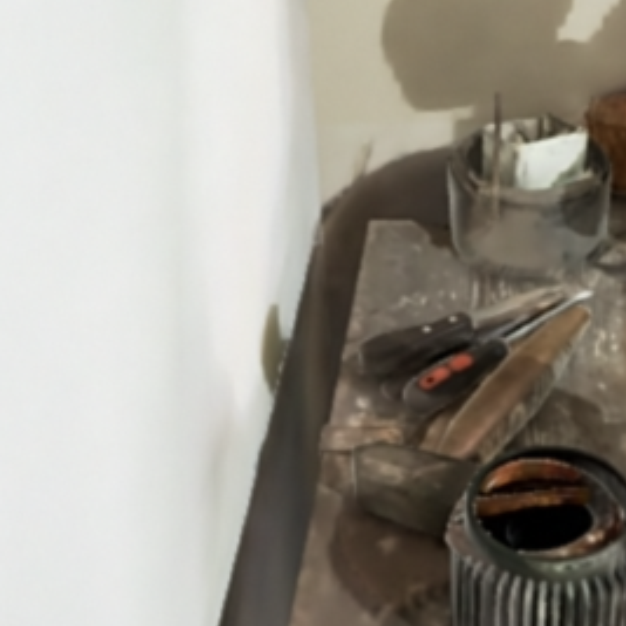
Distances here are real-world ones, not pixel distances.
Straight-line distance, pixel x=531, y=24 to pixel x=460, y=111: 0.12 m.
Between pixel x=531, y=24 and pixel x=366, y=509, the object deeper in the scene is pixel x=531, y=24.
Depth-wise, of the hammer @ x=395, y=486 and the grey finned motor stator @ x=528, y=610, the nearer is the grey finned motor stator.
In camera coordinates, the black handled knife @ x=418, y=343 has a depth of 1.40 m.
